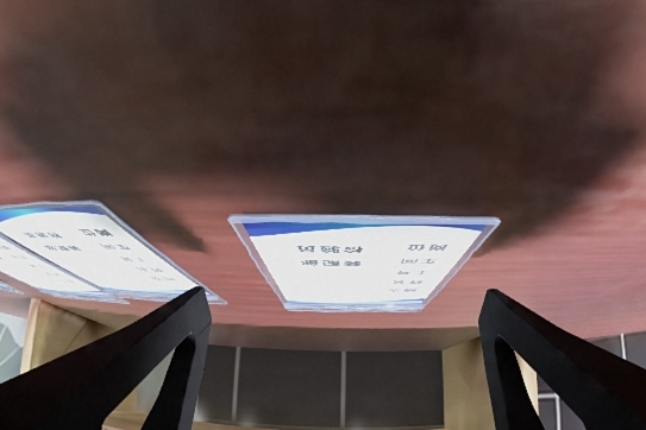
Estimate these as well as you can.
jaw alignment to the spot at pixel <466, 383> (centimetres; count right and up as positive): (12, -22)
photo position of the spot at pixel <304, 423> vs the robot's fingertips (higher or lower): lower
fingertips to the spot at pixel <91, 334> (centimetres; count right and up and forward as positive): (-24, -17, 13)
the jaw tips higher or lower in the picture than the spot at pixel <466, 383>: higher
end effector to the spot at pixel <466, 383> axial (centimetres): 13
